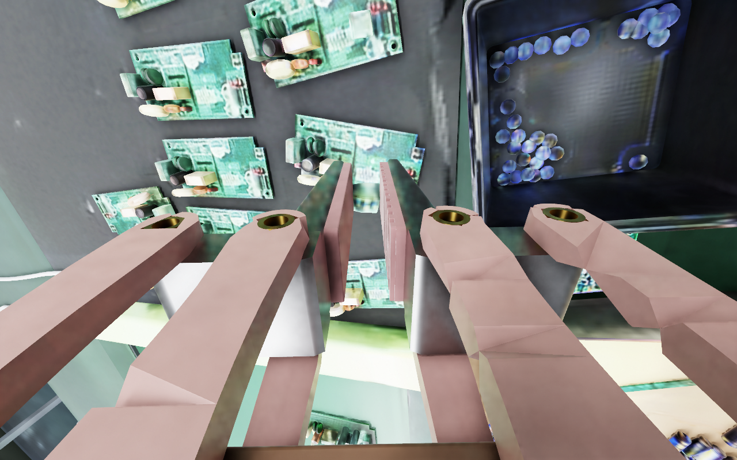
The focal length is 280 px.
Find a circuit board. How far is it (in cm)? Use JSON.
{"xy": [234, 178], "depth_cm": 21.6}
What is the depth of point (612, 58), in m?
0.14
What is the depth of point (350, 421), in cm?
32.3
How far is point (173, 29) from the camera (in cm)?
18.4
